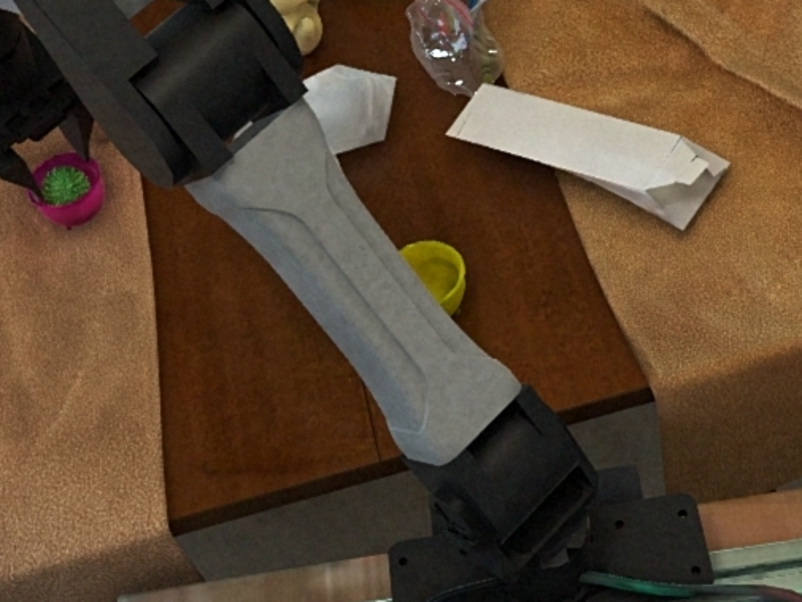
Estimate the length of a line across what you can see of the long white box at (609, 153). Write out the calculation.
True size ≈ 19.4 cm
Opposite edges: (473, 98), (708, 193)
Size in the image = √((708 − 473)² + (193 − 98)²) = 253 px
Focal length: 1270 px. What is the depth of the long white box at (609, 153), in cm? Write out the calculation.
Distance = focal length × true size ÷ size in the image = 1270 × 19.4 ÷ 253 = 97.4 cm
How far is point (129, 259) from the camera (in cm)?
99.1
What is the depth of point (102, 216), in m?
1.015
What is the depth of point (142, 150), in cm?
61.0
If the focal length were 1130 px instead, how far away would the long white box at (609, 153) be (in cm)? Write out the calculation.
Distance = focal length × true size ÷ size in the image = 1130 × 19.4 ÷ 253 = 86.6 cm
